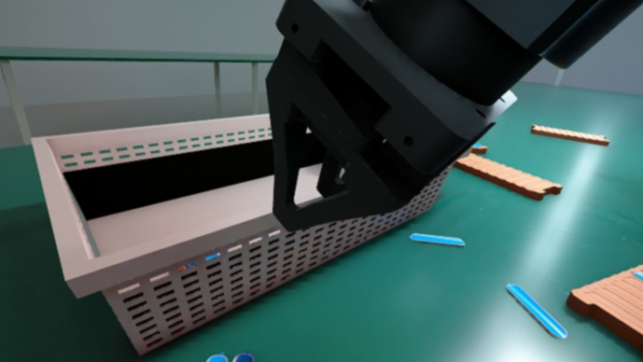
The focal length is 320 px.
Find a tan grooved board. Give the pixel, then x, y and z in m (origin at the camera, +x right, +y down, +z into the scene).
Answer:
[554,132], at (0.657, -0.138, 0.920)

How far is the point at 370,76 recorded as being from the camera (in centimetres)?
8.2

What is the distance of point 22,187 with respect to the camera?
1.380 ft

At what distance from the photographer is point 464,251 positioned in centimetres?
36.4

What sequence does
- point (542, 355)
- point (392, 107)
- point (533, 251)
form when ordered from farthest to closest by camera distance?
point (533, 251) > point (542, 355) > point (392, 107)

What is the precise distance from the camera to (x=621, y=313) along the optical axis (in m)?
0.276

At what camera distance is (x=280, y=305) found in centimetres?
27.0

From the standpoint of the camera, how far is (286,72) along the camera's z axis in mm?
110

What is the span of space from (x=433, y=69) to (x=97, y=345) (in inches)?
10.68

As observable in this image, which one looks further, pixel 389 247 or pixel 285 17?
pixel 389 247

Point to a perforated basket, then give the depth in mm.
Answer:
[221, 200], 425 mm

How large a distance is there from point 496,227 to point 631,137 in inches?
36.51

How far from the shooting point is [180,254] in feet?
0.609

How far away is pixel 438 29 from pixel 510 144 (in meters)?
0.847

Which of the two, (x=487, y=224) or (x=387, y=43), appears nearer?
(x=387, y=43)

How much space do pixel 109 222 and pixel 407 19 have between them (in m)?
0.381

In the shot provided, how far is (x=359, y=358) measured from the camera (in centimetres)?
23.0

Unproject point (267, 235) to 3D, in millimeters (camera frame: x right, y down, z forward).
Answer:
(-41, 41, 244)

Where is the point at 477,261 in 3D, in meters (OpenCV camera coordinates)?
(0.166, 0.086, 0.348)
